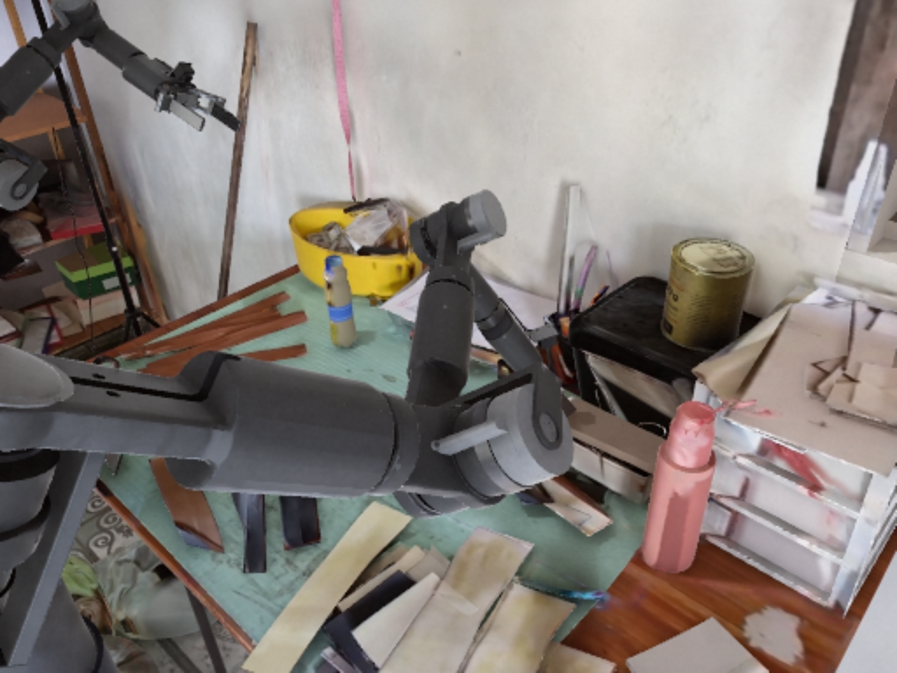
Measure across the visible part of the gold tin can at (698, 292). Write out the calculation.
Real size ≈ 10.2 cm
Opposite edges: (667, 288), (744, 299)
Apparent size = √((744 - 667)² + (299 - 288)²) = 78 px
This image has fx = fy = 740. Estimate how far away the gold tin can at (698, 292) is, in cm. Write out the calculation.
Distance from the camera = focal length · real size / apparent size = 740 · 10.2 / 78 = 96.8 cm
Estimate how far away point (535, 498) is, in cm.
101.0
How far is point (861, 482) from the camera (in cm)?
80.2
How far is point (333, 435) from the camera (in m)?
0.454
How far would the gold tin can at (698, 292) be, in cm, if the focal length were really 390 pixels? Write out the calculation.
Distance from the camera = focal length · real size / apparent size = 390 · 10.2 / 78 = 51.0 cm
